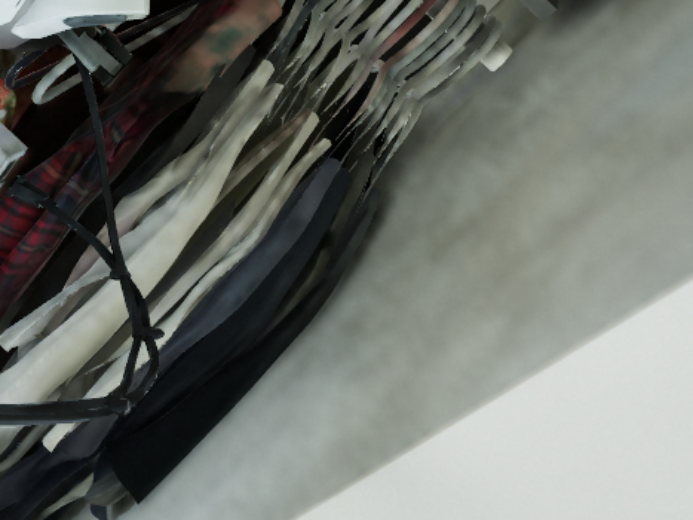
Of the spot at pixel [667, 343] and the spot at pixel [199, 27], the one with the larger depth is the spot at pixel [199, 27].
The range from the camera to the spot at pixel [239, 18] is 661mm.
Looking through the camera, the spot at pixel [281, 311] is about 644mm away.
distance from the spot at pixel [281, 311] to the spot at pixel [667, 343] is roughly 381mm
